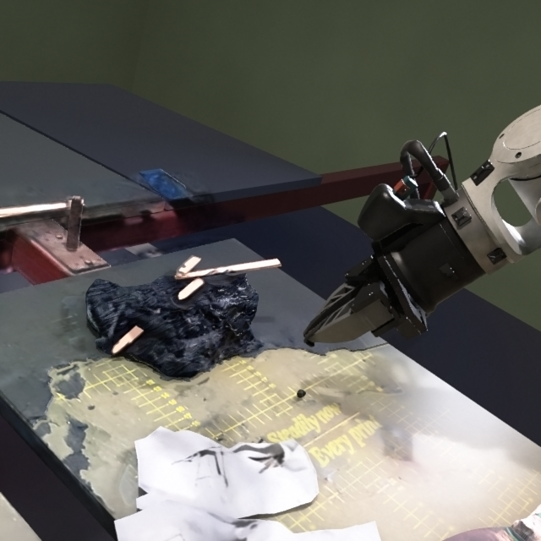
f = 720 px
distance from camera to the long wooden stick seen at (249, 267)? Answer in inches.
28.4 inches
distance from camera to the white rag seen at (217, 489)? Answer in inches.
20.7 inches
distance from camera to pixel (321, 539)? Answer in inches.
20.6 inches
distance from camera to pixel (26, 341)? Answer in inches.
24.7 inches
distance from camera to pixel (191, 363)? Answer in inches.
25.4 inches
